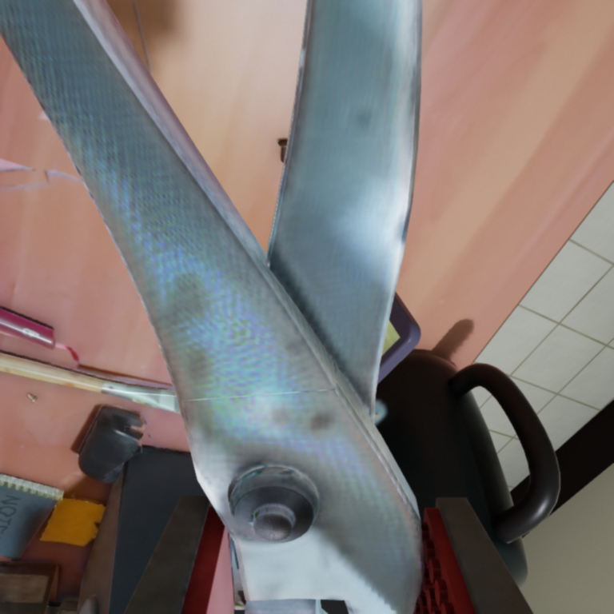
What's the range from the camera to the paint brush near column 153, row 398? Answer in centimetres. 40.4 cm
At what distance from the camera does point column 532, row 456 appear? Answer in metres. 0.319 m
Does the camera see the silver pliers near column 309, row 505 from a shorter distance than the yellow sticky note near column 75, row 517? Yes
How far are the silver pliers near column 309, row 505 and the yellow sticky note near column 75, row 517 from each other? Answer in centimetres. 47.3 cm
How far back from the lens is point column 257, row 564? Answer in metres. 0.081 m
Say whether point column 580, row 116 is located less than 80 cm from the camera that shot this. Yes
